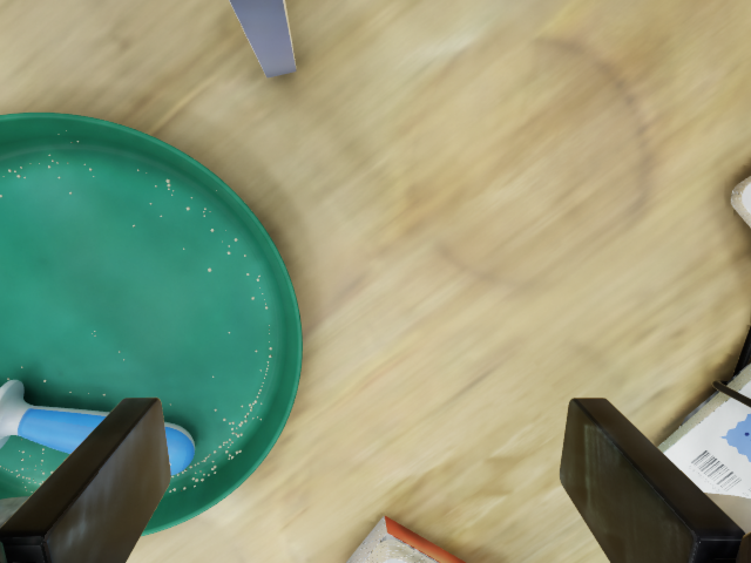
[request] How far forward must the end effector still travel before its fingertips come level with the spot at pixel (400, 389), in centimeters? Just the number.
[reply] 10.7
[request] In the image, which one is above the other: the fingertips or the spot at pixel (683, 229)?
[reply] the spot at pixel (683, 229)
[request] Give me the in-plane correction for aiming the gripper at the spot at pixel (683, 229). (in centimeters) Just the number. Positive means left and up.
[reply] (-15.9, +2.4)
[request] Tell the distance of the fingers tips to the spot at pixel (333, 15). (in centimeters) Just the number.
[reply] 16.2
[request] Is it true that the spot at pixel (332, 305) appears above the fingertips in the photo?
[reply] yes
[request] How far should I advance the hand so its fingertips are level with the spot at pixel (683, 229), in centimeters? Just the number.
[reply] 12.2
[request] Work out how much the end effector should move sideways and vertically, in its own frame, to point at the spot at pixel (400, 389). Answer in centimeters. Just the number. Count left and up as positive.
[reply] (-2.0, -5.5)
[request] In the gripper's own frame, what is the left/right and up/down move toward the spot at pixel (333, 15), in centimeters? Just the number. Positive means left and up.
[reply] (+1.1, +11.5)
